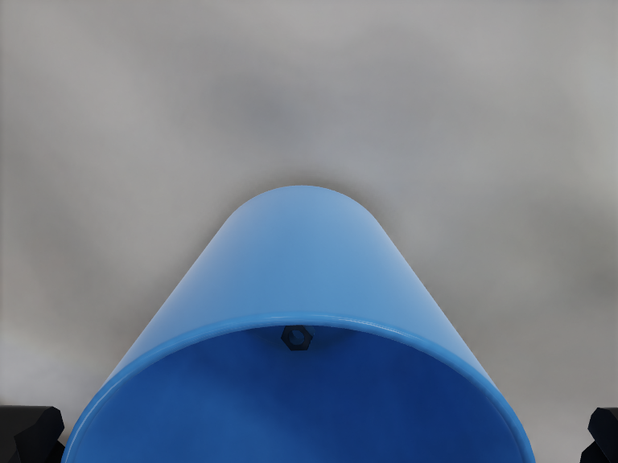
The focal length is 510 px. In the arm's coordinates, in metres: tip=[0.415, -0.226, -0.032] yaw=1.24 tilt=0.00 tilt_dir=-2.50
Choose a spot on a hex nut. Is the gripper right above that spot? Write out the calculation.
Hex nut: pixel (305, 329)
Going straight down, the gripper lands at: (319, 275)
Gap right in the picture ≈ -0.004 m
Gap up in the picture ≈ -0.017 m
Picture right, in the arm's axes = (cos(yaw), sin(yaw)) = (cos(1.24), sin(1.24)) = (0.325, 0.946)
Picture up, in the arm's axes = (-sin(yaw), cos(yaw)) = (-0.946, 0.325)
Move = gap right × picture right + gap up × picture up = -0.004 × (0.325, 0.946) + (-0.017) × (-0.946, 0.325) = (0.015, -0.009) m
Target = tip + move = (0.415, -0.226) + (0.015, -0.009) = (0.430, -0.235) m
Distance to move = √(0.015² + (-0.009)²) = 0.017 m
Lined up (within 0.02 m)? 0.017 < 0.02, so yes
